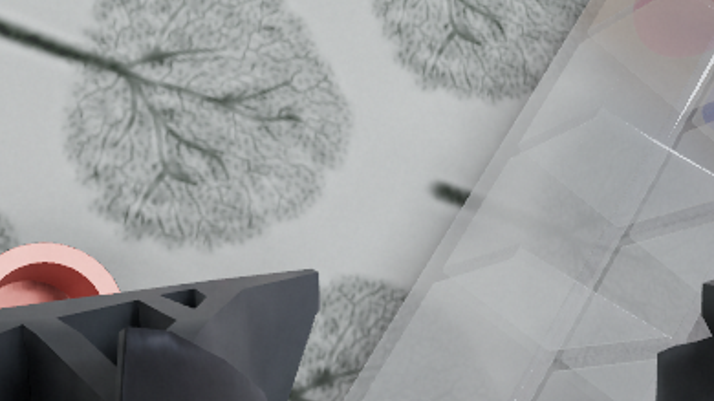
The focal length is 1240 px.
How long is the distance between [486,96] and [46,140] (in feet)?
0.27

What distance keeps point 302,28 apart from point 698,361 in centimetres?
13.1

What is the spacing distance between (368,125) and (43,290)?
65mm

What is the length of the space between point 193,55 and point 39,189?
35 millimetres

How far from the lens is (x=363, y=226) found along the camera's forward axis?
0.22 metres

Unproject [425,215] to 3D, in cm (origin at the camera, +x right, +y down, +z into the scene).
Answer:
(1.3, 0.3, 22.6)

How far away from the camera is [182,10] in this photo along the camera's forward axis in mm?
217

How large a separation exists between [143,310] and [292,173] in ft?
0.40

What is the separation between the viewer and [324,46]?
0.737 feet

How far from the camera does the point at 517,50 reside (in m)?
0.24

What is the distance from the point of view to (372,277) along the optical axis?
0.22 metres

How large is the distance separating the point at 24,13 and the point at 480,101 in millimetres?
83

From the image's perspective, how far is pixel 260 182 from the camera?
0.22 meters

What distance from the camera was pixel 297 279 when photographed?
0.388ft

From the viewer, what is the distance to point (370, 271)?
8.66 inches

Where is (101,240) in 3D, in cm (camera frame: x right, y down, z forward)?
(-4.2, 0.7, 20.5)

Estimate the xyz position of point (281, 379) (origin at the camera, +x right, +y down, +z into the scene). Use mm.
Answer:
(-7, 17, 116)

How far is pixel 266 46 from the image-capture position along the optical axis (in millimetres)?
221
